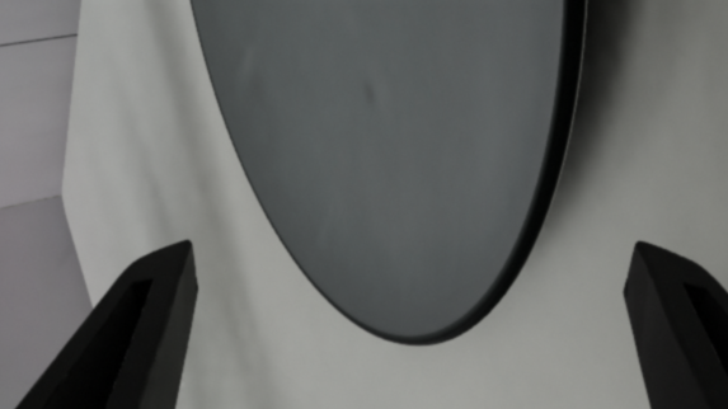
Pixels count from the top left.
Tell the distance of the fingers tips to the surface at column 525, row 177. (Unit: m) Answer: It measures 0.068 m.
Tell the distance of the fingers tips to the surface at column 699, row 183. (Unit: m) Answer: It measures 0.072 m.
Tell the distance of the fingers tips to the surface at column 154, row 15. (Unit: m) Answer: It measures 0.397 m.
